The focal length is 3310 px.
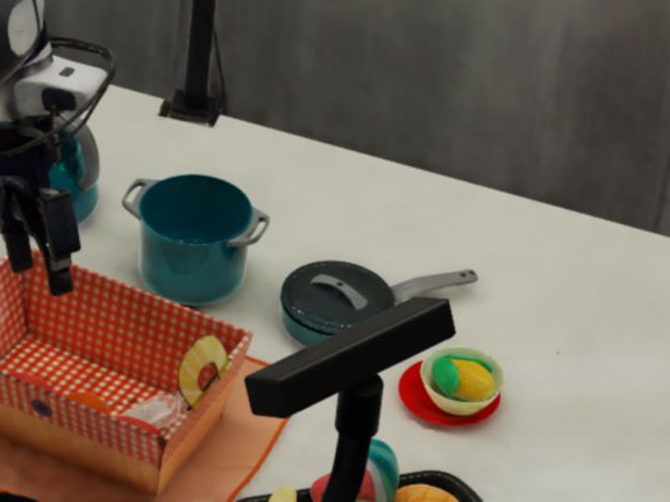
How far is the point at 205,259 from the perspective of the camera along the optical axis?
325.7 centimetres

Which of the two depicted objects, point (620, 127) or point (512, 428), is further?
point (620, 127)

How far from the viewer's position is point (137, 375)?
125.59 inches

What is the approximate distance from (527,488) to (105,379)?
420 millimetres

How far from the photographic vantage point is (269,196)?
135.71 inches

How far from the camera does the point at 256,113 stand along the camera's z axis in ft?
12.099

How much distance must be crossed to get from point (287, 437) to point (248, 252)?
28.1 cm

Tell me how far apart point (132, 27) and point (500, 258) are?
56.1 cm

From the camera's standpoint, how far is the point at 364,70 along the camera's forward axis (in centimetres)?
358.3

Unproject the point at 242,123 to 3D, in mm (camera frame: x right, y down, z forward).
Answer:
(-99, -136, 3543)

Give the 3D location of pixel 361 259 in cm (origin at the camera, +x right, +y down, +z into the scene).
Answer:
(2.7, 0.9, 337.7)

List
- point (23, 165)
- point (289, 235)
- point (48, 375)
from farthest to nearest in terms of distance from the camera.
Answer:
point (289, 235) → point (48, 375) → point (23, 165)

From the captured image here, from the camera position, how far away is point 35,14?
2.906 m

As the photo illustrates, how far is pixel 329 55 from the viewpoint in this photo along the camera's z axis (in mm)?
3588

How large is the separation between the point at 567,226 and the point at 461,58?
220mm

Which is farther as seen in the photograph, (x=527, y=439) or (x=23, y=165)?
(x=527, y=439)

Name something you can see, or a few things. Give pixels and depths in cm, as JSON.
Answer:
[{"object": "dark teal frying pan", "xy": [421, 288], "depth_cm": 331.0}, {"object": "teal pot", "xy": [191, 246], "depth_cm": 324.4}]

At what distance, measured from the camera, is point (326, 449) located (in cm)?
314.8
